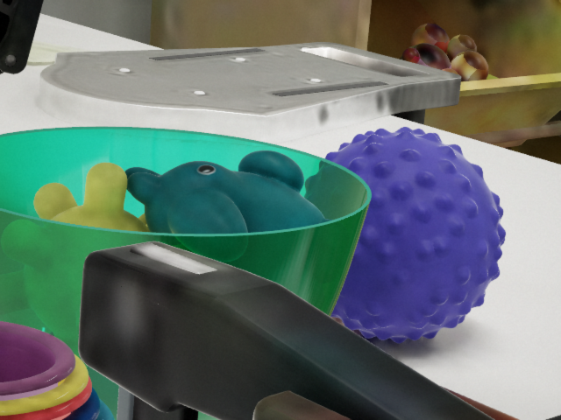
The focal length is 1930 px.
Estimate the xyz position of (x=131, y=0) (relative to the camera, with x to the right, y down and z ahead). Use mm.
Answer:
(-160, -227, 2085)

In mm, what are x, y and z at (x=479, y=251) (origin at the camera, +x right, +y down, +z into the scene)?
(78, 16, 755)

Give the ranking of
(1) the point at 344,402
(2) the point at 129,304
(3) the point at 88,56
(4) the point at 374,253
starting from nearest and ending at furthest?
(1) the point at 344,402 → (2) the point at 129,304 → (4) the point at 374,253 → (3) the point at 88,56

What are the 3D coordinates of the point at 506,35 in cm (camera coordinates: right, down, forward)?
(24.7, -19.1, 211.0)

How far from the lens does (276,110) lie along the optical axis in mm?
1114

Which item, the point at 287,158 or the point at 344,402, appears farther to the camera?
the point at 287,158

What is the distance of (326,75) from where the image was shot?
1230 mm

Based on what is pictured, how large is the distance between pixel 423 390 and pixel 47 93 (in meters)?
0.85

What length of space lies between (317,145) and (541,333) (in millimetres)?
331

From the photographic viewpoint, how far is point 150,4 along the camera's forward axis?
6.903 feet

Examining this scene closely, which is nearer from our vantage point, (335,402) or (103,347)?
(335,402)

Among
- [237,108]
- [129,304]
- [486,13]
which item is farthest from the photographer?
[486,13]

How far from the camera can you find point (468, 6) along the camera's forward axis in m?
2.14

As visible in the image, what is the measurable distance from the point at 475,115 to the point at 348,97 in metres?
0.80

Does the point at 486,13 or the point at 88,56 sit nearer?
the point at 88,56

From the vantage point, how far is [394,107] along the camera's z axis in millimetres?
1219

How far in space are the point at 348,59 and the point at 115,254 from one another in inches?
38.77

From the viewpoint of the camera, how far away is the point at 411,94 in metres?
1.23

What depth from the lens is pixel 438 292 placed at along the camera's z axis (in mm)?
751

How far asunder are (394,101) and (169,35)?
2.327 ft

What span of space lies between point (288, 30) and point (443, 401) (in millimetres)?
1479

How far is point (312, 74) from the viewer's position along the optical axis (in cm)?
122.9

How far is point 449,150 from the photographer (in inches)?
30.11
